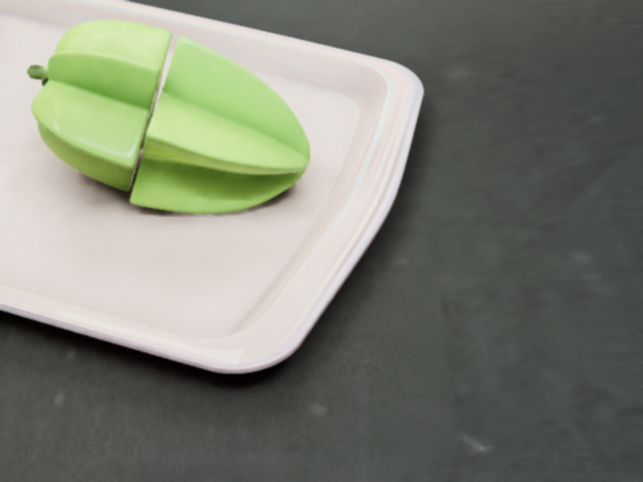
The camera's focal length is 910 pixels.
> I need the actual distance from point column 300, row 448 to point column 586, row 295, not the on-screen one.
About 9.4 centimetres.
> Give me the depth of point column 0, row 94.
About 30.5 centimetres.
> Tell me the distance between the camera and point column 586, row 295.
About 24.9 centimetres.
> How far back from the lens is point column 338, row 310?
About 24.1 centimetres.
